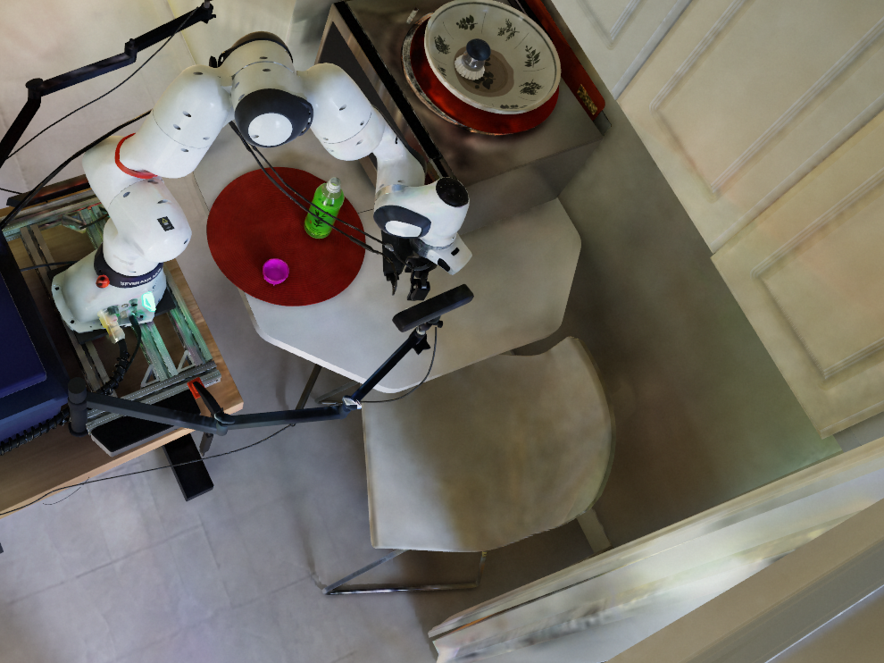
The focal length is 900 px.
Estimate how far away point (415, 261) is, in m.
1.840
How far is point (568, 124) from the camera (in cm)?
211.8
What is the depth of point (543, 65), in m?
2.118
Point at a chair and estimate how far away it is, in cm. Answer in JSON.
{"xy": [453, 483], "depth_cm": 220.9}
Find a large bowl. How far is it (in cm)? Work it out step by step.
Location: (513, 74)
Endpoints: (427, 24), (557, 88)
Size in pixels = √((557 − 427)² + (88 − 24)²) = 145 px
True size ≈ 33.0 cm
Depth = focal length × true size / size in pixels = 900 × 33.0 / 145 = 204.8 cm
